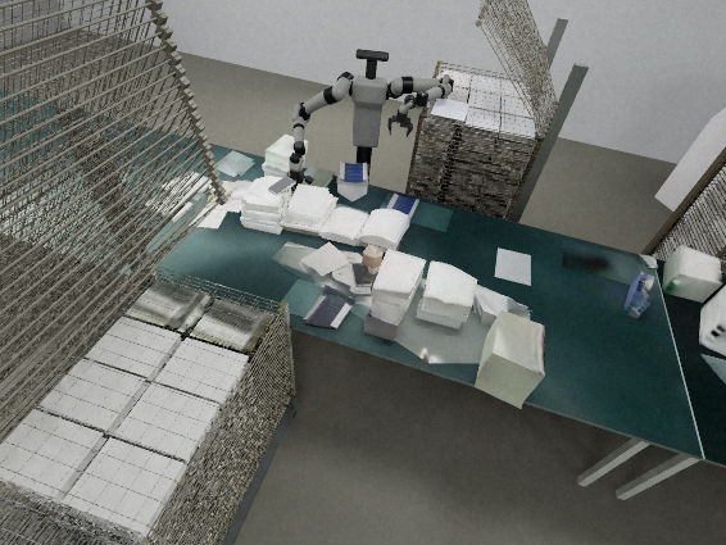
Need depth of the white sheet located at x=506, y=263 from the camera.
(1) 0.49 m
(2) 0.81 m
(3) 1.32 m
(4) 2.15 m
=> (4) 2.15 m
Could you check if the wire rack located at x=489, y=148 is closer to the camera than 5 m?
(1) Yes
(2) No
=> (1) Yes
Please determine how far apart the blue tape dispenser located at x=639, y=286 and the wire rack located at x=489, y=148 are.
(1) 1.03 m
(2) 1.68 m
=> (1) 1.03 m
